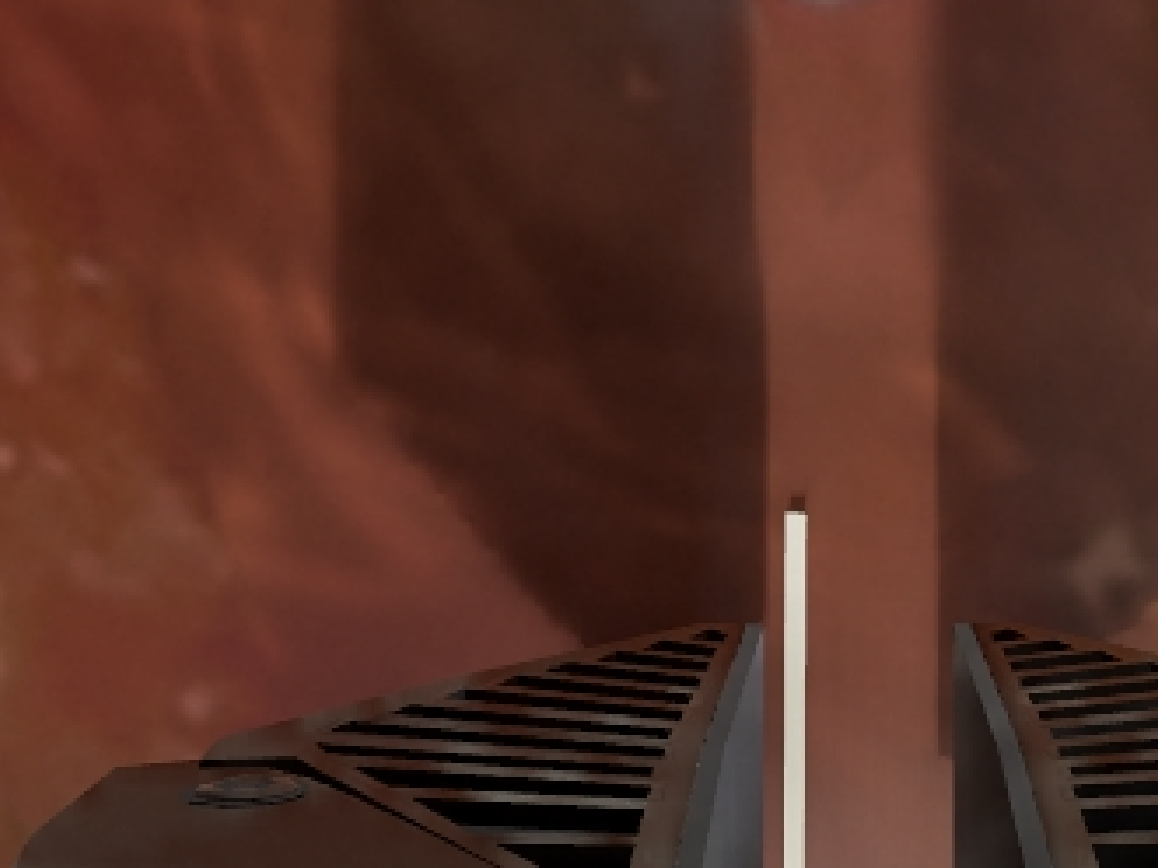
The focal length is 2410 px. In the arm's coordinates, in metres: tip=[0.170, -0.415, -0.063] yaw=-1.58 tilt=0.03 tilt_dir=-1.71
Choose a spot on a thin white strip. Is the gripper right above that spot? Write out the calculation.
Thin white strip: pixel (788, 568)
Where the gripper would land: (847, 761)
Error right in the image ≈ -0.005 m
Error up in the image ≈ 0.015 m
Image right, in the arm's axes = (cos(yaw), sin(yaw)) = (cos(-1.58), sin(-1.58)) = (-0.009, -1.000)
Image up, in the arm's axes = (-sin(yaw), cos(yaw)) = (1.000, -0.009)
Move = error right × image right + error up × image up = -0.005 × (-0.009, -1.000) + 0.015 × (1.000, -0.009) = (0.015, 0.005) m
New position = tip + move = (0.170, -0.415) + (0.015, 0.005) = (0.185, -0.410) m
Distance to move = √(0.015² + 0.005²) = 0.016 m
Lined up (within 0.02 m)? 0.016 < 0.02, so yes
